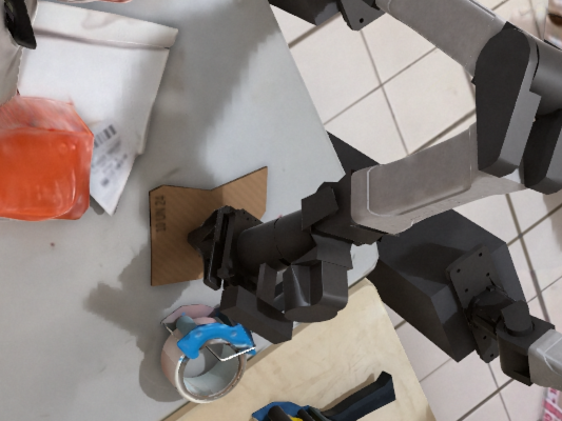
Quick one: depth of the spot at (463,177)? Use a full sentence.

From the viewpoint of this photo, the spot at (463,177) is 96.6 centimetres away.

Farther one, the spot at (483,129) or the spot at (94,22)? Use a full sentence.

Comparing the spot at (483,129) with the spot at (94,22), the object at greater depth is the spot at (94,22).

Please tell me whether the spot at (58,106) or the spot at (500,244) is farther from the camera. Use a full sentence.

When the spot at (58,106) and the spot at (500,244) are compared by camera distance, the farther is the spot at (500,244).

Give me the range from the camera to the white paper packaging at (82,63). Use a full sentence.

The distance from the camera to the white paper packaging at (82,63) comes out to 115.1 centimetres.

